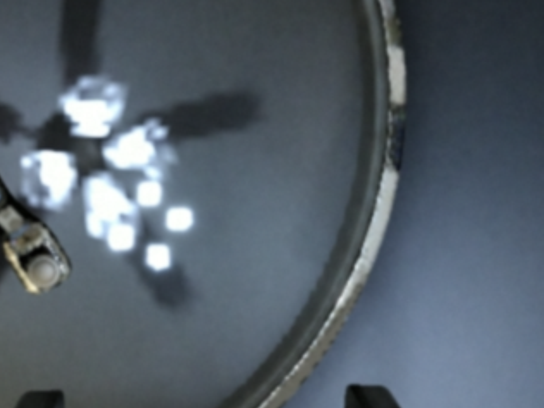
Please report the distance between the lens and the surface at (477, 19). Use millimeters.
Roughly 310 mm from the viewpoint.
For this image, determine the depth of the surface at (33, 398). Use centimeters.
It's 14.4 cm away.
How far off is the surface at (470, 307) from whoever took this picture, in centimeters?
30.8 cm.
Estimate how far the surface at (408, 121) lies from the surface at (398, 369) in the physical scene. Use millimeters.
approx 73 mm
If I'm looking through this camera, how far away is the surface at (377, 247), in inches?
About 11.5 in from the camera.
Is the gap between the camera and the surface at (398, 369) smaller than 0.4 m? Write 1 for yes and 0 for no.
1
